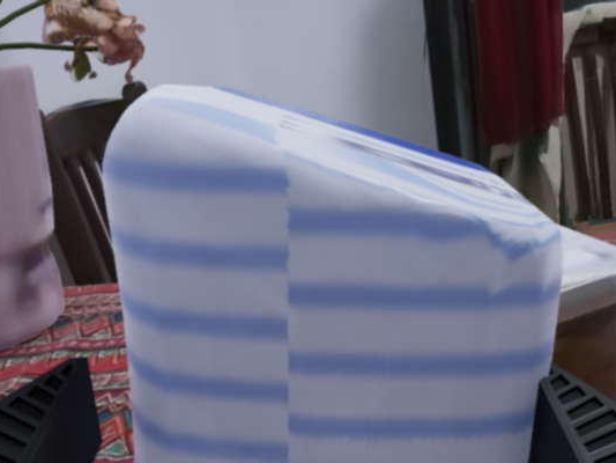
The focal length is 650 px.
What's the camera depth reading for the artificial flowers at (83,30)?
a) 73.9cm
b) 39.6cm

a

Where along the depth axis is the spot at (472,267), counting from the camera?
a) 13.7cm
b) 21.7cm

a

What depth would a depth sensor at the camera report for the spot at (496,289)?
a) 25.4cm
b) 13.9cm

b

What's the distance from my viewpoint to the spot at (230,276)?
a) 14.0cm
b) 44.7cm
c) 25.0cm
d) 7.8cm

a

Estimate depth: the spot at (160,122).
a) 8.7cm
b) 13.9cm
c) 5.5cm
d) 3.4cm

b

Find the depth of the spot at (395,392).
a) 14.7cm
b) 6.8cm

a

Would you say the spot at (450,408) lies more than 30cm from where the camera is?
a) No
b) Yes

a

